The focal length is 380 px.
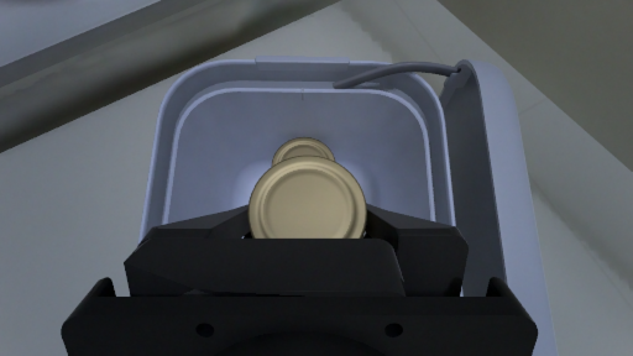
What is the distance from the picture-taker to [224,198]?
0.30 meters

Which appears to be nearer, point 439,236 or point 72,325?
point 72,325

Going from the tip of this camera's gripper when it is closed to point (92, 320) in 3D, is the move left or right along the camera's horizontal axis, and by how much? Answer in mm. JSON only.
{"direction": "left", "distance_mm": 43}

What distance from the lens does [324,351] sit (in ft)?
0.25

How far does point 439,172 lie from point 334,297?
132 millimetres

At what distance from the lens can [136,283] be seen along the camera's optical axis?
0.322ft

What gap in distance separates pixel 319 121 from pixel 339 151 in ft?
0.20

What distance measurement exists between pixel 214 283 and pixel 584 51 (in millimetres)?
241

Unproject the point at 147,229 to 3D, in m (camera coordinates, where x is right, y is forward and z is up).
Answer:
(-0.081, 0.183, -0.025)

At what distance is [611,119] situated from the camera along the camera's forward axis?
233 mm

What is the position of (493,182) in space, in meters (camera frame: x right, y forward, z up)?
(0.076, 0.163, -0.002)

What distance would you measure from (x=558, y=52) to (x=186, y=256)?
0.25 metres

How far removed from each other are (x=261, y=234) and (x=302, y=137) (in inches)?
5.66

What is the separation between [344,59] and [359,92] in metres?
0.02

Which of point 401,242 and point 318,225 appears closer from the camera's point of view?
point 401,242

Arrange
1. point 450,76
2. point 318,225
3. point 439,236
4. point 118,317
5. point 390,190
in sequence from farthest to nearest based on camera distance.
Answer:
point 390,190 → point 450,76 → point 318,225 → point 439,236 → point 118,317

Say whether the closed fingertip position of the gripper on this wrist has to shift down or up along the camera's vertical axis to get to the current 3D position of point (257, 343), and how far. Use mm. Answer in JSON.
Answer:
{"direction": "down", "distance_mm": 17}

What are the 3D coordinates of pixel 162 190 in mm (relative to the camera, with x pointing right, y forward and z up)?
(-81, 200, -7)

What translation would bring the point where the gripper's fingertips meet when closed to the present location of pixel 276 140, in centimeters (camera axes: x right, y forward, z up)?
(-2.7, 10.3, 4.6)

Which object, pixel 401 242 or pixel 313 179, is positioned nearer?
pixel 401 242

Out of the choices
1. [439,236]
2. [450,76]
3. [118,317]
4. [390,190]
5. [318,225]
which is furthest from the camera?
[390,190]

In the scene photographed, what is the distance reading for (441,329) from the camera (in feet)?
0.27

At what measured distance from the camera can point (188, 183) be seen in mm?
223

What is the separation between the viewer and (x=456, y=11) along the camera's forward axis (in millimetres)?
277

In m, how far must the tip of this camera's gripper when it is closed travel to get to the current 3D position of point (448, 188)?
0.07

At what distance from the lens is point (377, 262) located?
9.4 cm

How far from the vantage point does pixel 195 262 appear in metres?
0.10
